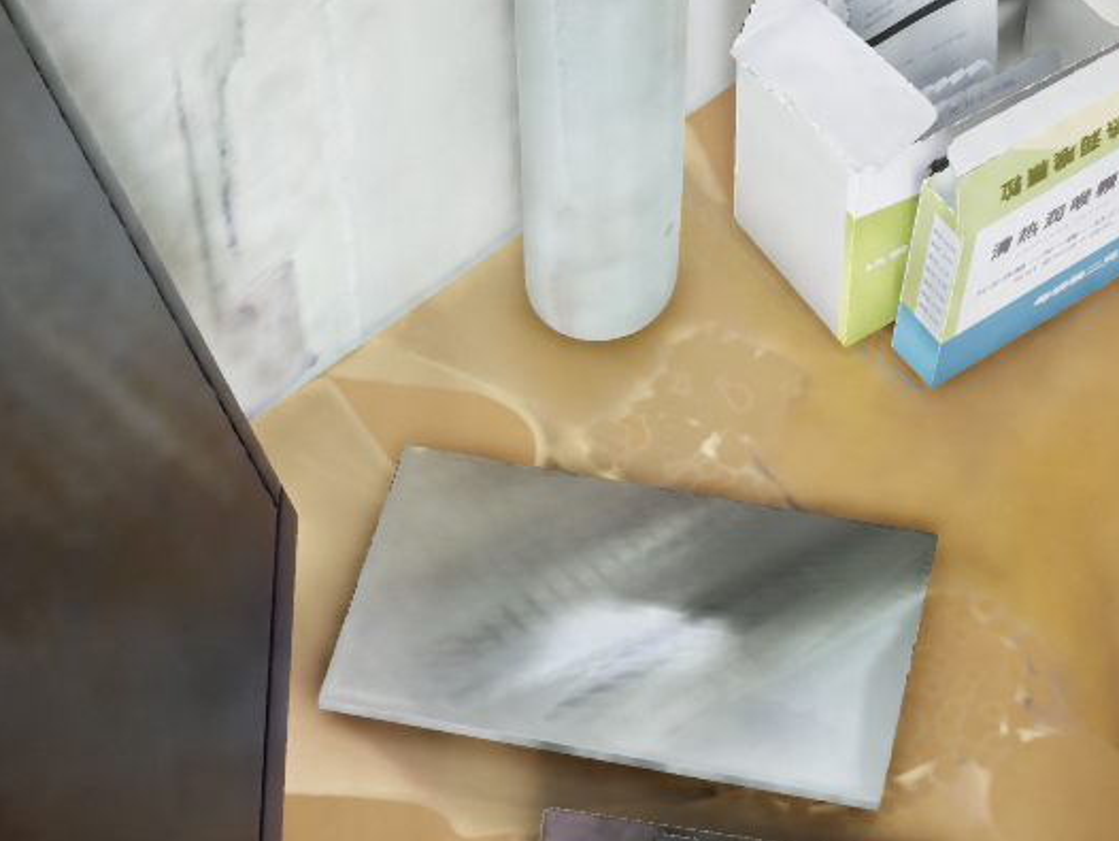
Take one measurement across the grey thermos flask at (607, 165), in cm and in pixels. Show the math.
True size ≈ 5.4 cm
Opposite edges: (521, 165), (682, 165)
Size in pixels = 682 − 521 = 161 px
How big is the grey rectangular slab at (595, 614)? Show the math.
True size ≈ 18.5 cm
Opposite edges: (361, 572), (908, 672)
Size in pixels = √((908 − 361)² + (672 − 572)²) = 556 px
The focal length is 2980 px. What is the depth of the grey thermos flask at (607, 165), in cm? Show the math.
Distance from the camera = focal length × true size / size in pixels = 2980 × 5.4 / 161 = 100.0 cm
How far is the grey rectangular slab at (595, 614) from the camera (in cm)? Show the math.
Distance from the camera = focal length × true size / size in pixels = 2980 × 18.5 / 556 = 99.2 cm
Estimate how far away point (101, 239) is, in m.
0.744
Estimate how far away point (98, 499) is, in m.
0.721
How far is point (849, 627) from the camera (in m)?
0.986
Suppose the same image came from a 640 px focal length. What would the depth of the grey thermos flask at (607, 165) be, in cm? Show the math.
Distance from the camera = focal length × true size / size in pixels = 640 × 5.4 / 161 = 21.5 cm
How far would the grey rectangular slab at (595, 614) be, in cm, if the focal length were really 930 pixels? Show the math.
Distance from the camera = focal length × true size / size in pixels = 930 × 18.5 / 556 = 30.9 cm
